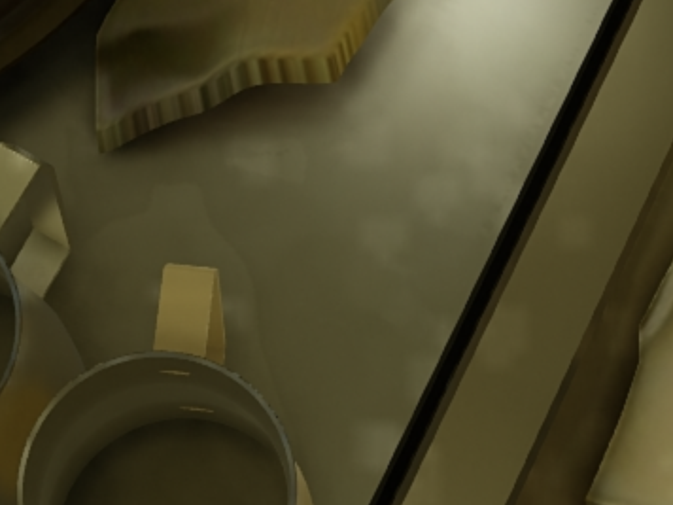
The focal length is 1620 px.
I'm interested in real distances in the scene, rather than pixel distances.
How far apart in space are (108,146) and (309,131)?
0.230 ft

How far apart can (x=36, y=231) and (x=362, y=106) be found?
124 mm

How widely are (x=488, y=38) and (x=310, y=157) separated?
0.078m

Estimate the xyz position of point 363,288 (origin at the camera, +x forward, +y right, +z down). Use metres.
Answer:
(0.552, 0.009, 0.012)

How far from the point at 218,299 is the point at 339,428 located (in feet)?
0.279

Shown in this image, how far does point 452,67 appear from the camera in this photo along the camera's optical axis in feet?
1.895

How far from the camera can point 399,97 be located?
1.882ft

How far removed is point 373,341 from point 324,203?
0.052m

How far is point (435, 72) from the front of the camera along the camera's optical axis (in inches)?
22.71

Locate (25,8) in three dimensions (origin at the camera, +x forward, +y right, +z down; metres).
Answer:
(0.565, -0.109, -0.085)

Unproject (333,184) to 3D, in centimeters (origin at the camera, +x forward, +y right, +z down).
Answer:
(56.3, -0.1, -2.4)

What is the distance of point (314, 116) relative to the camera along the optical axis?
0.571 metres

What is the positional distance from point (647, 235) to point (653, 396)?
6.5cm

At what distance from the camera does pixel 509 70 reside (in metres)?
0.578

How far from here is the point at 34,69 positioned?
573 millimetres

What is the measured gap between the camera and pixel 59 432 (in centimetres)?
43.8

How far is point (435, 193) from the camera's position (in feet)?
1.846

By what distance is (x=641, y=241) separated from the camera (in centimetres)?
55.9
